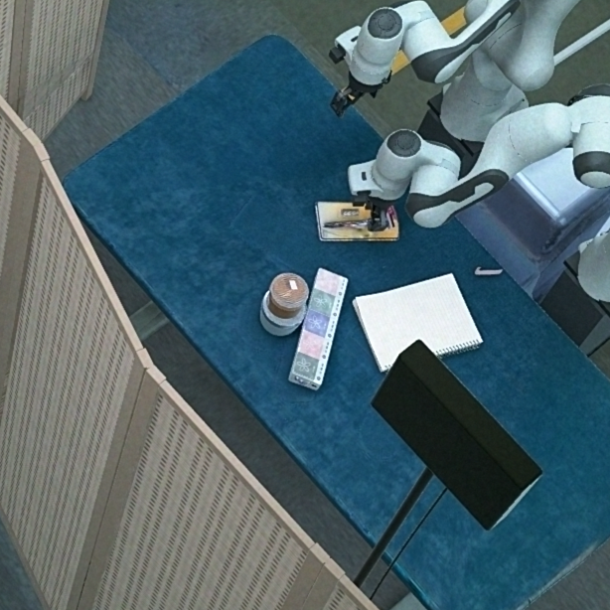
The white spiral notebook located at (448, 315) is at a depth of 4.43m.
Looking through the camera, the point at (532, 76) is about 4.31m away.
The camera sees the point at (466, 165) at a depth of 4.73m.
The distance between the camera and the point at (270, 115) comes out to 4.58m.
